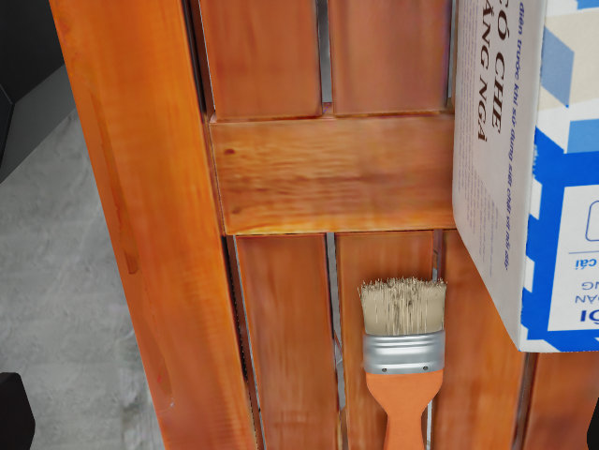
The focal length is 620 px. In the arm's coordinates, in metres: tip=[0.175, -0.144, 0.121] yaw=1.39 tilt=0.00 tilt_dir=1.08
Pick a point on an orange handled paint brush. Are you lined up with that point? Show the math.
Orange handled paint brush: at (404, 393)
Spot straight below the gripper: (314, 117)
Error right in the picture ≈ 0.042 m
Error up in the picture ≈ -0.128 m
Picture right, in the arm's axes = (cos(yaw), sin(yaw)) = (cos(1.39), sin(1.39)) = (0.180, 0.984)
Picture up, in the arm's axes = (-sin(yaw), cos(yaw)) = (-0.984, 0.180)
Move = error right · picture right + error up · picture up = 0.042 · (0.180, 0.984) + (-0.128) · (-0.984, 0.180) = (0.134, 0.018) m
New position = tip + move = (0.175, -0.144) + (0.134, 0.018) = (0.309, -0.126) m
Length of the move = √(0.134² + 0.018²) = 0.135 m
Lined up (within 0.02 m)? 0.135 ≥ 0.02, so no
